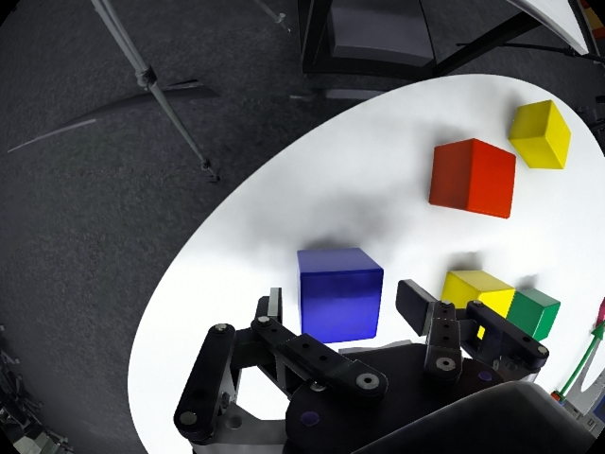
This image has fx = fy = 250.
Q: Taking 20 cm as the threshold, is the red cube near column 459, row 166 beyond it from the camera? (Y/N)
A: N
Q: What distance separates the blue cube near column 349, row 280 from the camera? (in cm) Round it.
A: 14
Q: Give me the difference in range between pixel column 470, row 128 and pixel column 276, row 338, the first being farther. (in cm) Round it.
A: 8
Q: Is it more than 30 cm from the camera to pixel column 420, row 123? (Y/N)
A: N
